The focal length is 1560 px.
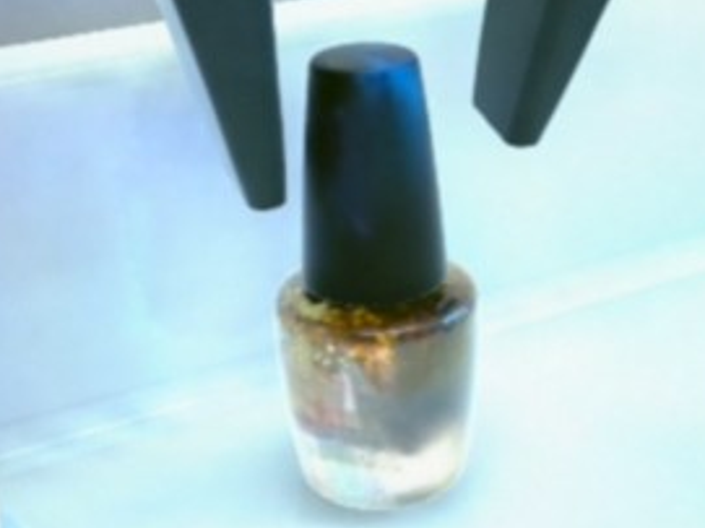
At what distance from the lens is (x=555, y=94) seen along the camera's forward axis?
0.238 meters

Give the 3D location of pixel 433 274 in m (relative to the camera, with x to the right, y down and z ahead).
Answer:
(0.012, 0.002, 0.236)

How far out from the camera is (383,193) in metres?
0.227

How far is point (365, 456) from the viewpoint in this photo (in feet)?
0.790

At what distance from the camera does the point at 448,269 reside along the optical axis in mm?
247

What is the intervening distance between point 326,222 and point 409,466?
0.041 meters

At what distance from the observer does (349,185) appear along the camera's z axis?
227mm

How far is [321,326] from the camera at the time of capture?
0.767ft

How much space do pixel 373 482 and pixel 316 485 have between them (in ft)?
0.038

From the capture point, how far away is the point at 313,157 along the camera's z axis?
230 mm

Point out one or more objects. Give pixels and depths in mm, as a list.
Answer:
- small clear bottle [417, 381]: 235 mm

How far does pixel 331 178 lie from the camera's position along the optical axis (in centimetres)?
22.8

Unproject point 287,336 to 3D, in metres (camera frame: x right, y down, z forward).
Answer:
(-0.010, 0.011, 0.239)
